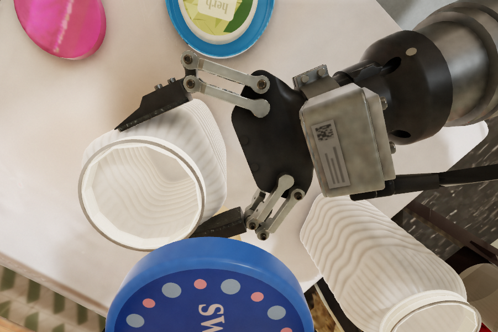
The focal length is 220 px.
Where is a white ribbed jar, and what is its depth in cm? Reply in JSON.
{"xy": [394, 296], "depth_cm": 21.4}
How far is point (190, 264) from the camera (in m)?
0.079
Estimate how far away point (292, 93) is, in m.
0.138
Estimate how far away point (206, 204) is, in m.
0.172
